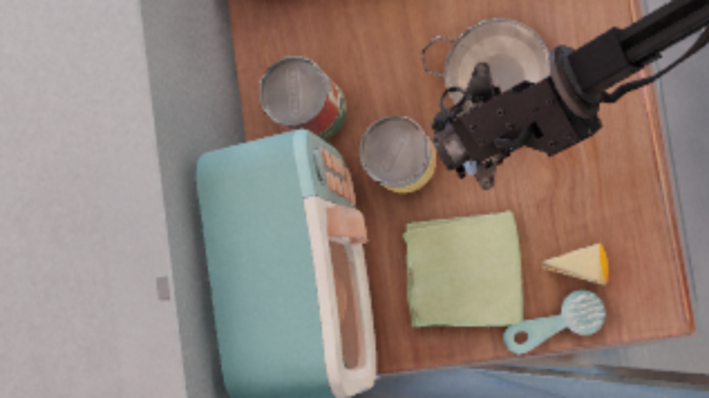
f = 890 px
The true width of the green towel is eleven centimetres.
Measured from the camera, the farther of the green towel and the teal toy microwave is the green towel.
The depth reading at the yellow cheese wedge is eighty centimetres.
